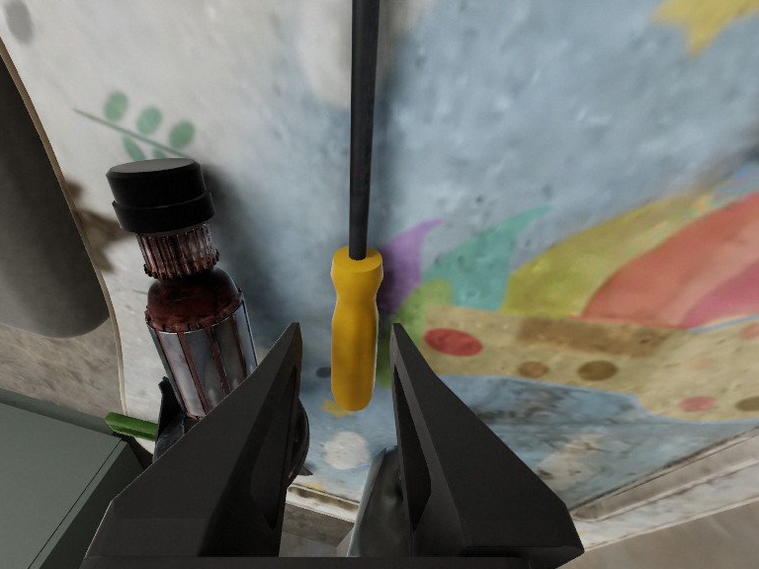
| depth of the green utility knife | 273 mm |
| the spot at <168, 53> offset from gripper (L/R) | 50 mm to the left |
| gripper advance to level with the spot at <168, 53> | 29 mm |
| L/R of the green utility knife w.r.t. gripper | left |
| range to the spot at <301, 124> from gripper tips | 73 mm |
